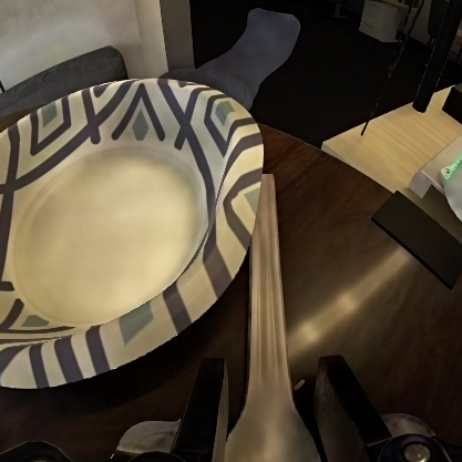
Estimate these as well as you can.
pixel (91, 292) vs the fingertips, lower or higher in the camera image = higher
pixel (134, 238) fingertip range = 79 millimeters
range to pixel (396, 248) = 114 millimeters
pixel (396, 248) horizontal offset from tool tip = right by 59 millimeters
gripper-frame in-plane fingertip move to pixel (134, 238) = left by 55 millimeters and up by 38 millimeters
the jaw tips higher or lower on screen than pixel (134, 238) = lower
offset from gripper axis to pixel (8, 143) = left by 132 millimeters and up by 87 millimeters
